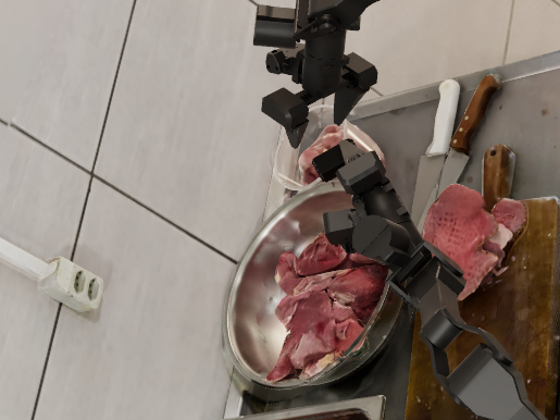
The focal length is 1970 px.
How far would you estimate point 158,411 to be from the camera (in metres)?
2.918

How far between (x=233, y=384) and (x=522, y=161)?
1.843 feet

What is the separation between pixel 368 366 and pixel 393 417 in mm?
109

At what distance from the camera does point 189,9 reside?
3.111 meters

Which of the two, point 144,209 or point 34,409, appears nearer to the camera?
point 34,409

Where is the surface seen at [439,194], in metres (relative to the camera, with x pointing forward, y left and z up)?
(2.869, -0.232, 0.023)

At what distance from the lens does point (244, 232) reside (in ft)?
10.236

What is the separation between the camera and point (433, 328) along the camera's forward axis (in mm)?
2453

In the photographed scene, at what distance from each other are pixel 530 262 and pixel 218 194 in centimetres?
56.3

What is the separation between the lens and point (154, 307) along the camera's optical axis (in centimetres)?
294.8

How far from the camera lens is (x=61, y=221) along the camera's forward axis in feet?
9.309

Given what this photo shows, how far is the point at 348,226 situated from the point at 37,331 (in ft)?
1.528

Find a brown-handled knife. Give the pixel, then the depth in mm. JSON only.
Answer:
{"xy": [473, 110], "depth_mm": 2983}

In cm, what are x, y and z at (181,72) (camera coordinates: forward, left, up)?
(307.2, 15.4, 21.4)

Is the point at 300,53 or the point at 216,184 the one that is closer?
the point at 300,53

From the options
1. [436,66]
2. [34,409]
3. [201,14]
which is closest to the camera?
[34,409]

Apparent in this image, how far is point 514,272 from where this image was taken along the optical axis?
9.096 ft

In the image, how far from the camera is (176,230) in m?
3.009
